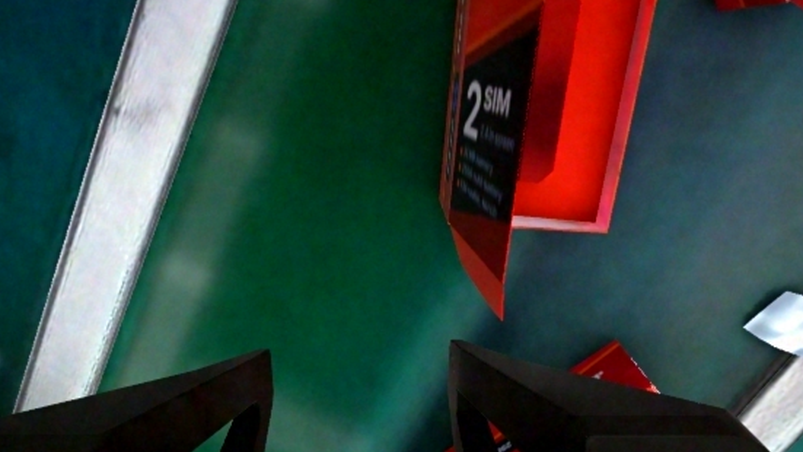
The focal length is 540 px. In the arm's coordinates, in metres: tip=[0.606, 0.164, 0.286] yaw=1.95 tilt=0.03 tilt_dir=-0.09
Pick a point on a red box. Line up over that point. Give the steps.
Red box: at (560, 145)
Going straight down, the gripper lands at: (374, 185)
Error right in the image: about 0.094 m
Error up in the image: about 0.029 m
Image right, in the arm's axes = (cos(yaw), sin(yaw)) = (cos(1.95), sin(1.95)) = (-0.370, 0.929)
Image up, in the arm's axes = (-sin(yaw), cos(yaw)) = (-0.929, -0.370)
Move = error right * image right + error up * image up = 0.094 * (-0.370, 0.929) + 0.029 * (-0.929, -0.370) = (-0.062, 0.077) m
Goal = tip + move = (0.606, 0.164) + (-0.062, 0.077) = (0.544, 0.241) m
Length of the move = sqrt((-0.062)^2 + 0.077^2) = 0.099 m
Already lined up (within 0.02 m)? 0.099 >= 0.02, so no
